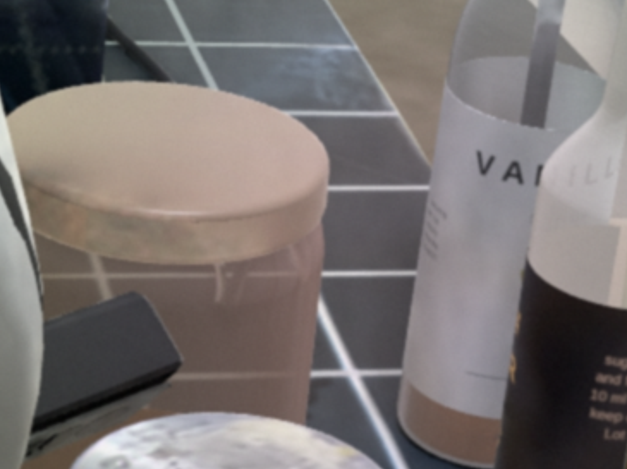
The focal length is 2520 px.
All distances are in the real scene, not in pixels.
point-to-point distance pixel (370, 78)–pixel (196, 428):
0.8 m
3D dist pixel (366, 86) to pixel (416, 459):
0.4 m
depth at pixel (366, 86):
1.4 m
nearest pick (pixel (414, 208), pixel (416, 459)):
pixel (416, 459)
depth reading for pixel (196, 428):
0.6 m
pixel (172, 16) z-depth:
1.5 m
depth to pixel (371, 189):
1.3 m
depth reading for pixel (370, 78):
1.5 m
